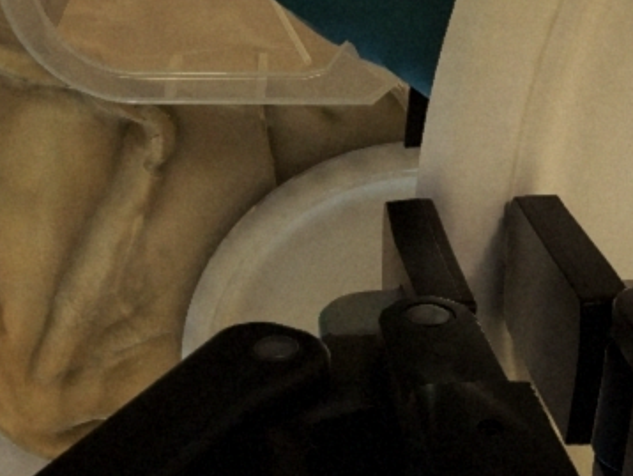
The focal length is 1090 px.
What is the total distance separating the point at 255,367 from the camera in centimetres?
11.6

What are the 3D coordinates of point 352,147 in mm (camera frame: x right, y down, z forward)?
(19, -48, 593)

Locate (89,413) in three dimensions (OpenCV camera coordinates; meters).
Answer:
(-0.132, 0.102, 0.623)

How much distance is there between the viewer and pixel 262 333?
0.12m

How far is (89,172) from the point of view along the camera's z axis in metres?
0.58

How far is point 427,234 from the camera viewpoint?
6.08 inches

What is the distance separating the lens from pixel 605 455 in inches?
5.22

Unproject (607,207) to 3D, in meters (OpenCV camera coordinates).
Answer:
(0.050, -0.005, 0.195)

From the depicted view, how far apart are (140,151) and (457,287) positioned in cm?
44.3

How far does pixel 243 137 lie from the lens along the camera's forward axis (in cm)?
57.4

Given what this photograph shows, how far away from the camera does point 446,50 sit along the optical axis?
16.0cm

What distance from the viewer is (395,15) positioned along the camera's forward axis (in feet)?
1.10

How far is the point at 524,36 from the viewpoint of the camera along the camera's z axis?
158 mm
